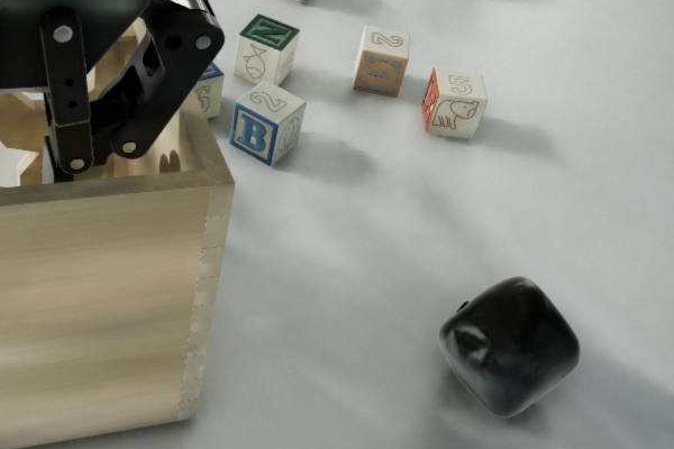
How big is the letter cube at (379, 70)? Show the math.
Actual size ~ 4.2 cm
Opposite edges: (375, 94), (388, 29)
Size in the image = sqrt((388 - 375)**2 + (94 - 29)**2) = 66 px
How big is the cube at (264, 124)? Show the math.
Actual size ~ 4.2 cm
Opposite edges: (249, 154), (283, 89)
Size in the image = sqrt((283 - 249)**2 + (154 - 89)**2) = 73 px
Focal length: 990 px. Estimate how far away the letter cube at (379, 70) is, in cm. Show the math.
Distance from the camera = focal length * actual size / size in the image = 990 * 4.2 / 66 = 63.0 cm
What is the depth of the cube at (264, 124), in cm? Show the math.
Distance from the camera = focal length * actual size / size in the image = 990 * 4.2 / 73 = 57.0 cm
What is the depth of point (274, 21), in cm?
62.0
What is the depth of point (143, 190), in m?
0.334
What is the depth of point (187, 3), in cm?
32.3
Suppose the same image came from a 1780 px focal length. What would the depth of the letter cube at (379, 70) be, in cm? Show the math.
Distance from the camera = focal length * actual size / size in the image = 1780 * 4.2 / 66 = 113.3 cm
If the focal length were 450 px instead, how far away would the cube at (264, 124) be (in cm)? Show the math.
Distance from the camera = focal length * actual size / size in the image = 450 * 4.2 / 73 = 25.9 cm
